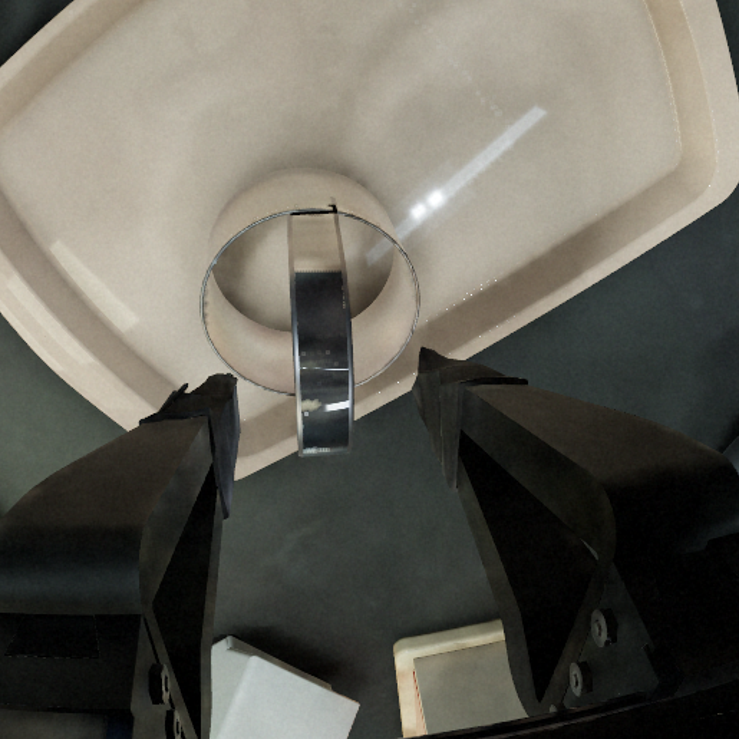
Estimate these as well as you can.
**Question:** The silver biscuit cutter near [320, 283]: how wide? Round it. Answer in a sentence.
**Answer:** Edge to edge, the silver biscuit cutter near [320, 283] spans 6 centimeters.

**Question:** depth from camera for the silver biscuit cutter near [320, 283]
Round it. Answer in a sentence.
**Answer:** In this image, the depth of the silver biscuit cutter near [320, 283] is roughly 14 centimeters.

